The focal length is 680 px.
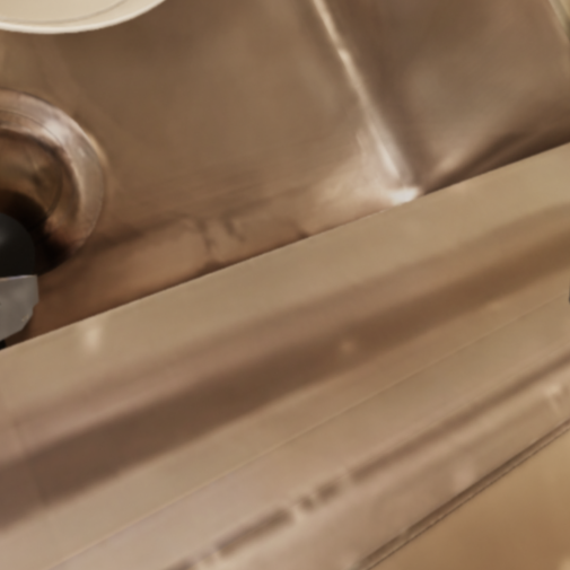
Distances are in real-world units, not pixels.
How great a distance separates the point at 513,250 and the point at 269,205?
0.169m

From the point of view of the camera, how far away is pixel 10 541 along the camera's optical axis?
0.176 meters

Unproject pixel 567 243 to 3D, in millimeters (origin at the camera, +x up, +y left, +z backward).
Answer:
(18, -114, -279)

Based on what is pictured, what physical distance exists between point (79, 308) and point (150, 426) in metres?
0.163

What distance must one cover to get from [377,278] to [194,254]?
0.160 m

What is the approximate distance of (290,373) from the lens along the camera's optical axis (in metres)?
0.216

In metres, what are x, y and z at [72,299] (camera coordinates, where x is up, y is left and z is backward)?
(-0.006, 0.105, -0.342)

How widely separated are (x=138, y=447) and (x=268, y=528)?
0.134 feet

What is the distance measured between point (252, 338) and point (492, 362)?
0.283 ft

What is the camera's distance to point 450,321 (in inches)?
9.68

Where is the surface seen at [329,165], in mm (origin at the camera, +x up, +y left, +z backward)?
(76, -28, -424)

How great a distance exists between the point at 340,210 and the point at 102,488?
0.870 feet

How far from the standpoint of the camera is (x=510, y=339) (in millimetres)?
250

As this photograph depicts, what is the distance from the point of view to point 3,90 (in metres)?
0.349

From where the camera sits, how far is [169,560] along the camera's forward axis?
0.182 metres

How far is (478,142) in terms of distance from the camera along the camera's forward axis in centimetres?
38.7

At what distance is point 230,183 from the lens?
0.393 meters

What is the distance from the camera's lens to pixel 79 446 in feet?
0.611
